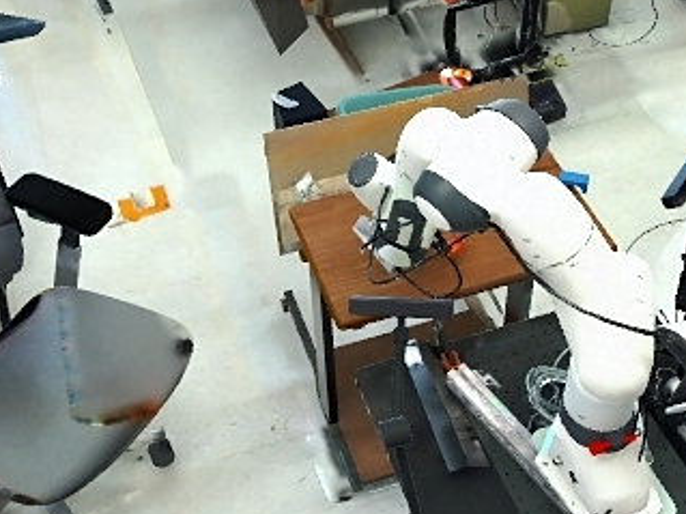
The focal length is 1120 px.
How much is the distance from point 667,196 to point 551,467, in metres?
0.54 m
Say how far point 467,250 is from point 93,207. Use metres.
0.78 m
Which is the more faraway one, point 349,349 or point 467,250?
point 349,349
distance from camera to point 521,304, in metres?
2.76 m
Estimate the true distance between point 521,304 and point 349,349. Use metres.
0.51 m
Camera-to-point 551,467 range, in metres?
1.92 m
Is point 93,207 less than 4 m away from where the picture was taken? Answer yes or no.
yes
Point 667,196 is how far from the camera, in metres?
2.07 m
